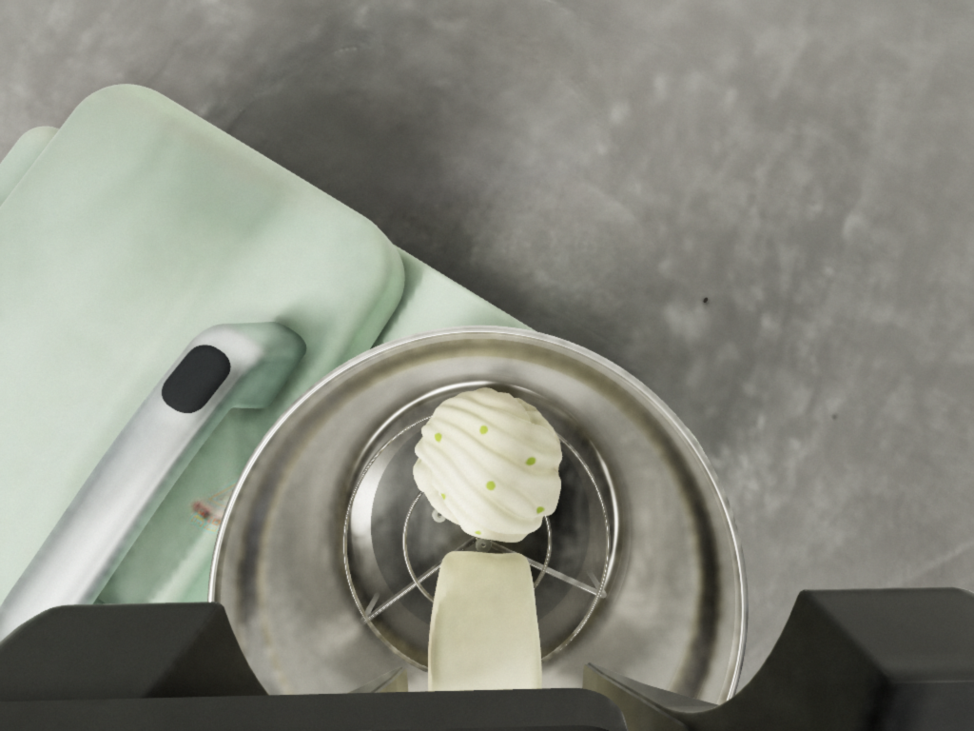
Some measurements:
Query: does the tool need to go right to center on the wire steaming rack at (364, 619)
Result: no
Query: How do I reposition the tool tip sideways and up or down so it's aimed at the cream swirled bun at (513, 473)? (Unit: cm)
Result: right: 0.7 centimeters, up: 5.2 centimeters
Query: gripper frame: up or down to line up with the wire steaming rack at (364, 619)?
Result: down
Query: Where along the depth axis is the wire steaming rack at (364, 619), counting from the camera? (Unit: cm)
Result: 18.3 centimeters
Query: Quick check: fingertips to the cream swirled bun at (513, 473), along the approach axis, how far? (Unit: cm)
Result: 3.2 centimeters
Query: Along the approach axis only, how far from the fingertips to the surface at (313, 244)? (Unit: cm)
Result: 9.7 centimeters
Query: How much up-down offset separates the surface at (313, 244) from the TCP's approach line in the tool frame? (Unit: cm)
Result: up: 12.5 centimeters
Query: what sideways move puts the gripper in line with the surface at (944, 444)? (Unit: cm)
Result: right: 27.8 centimeters
